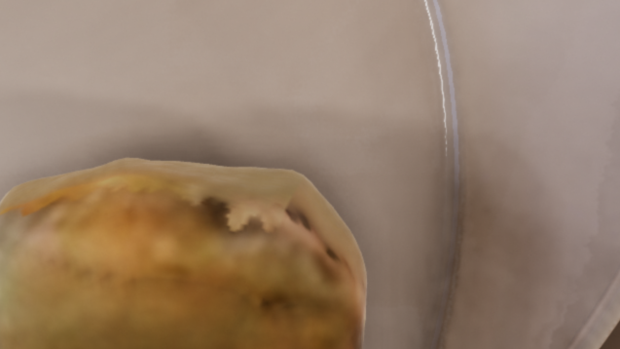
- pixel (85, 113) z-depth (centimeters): 14
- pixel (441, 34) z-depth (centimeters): 15
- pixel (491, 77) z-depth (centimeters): 14
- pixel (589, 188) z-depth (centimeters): 13
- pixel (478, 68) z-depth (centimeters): 14
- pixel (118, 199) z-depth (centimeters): 11
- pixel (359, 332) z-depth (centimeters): 12
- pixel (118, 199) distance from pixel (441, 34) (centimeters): 7
